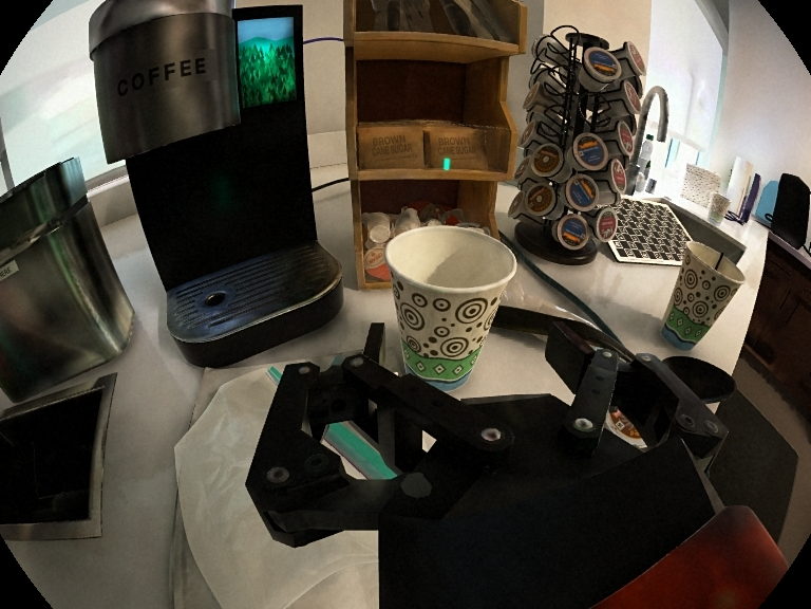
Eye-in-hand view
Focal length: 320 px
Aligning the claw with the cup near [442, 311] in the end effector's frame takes 9mm left and 3mm up.
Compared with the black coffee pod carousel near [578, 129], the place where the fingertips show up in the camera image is lower.
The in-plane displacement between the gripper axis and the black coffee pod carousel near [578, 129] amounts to 219mm right and 188mm up.
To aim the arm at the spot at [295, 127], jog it 150mm left and 154mm up.
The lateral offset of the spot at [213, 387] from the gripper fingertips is 202mm left.
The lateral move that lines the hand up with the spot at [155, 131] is 192mm left.
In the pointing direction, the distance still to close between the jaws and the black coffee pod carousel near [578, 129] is 270mm.
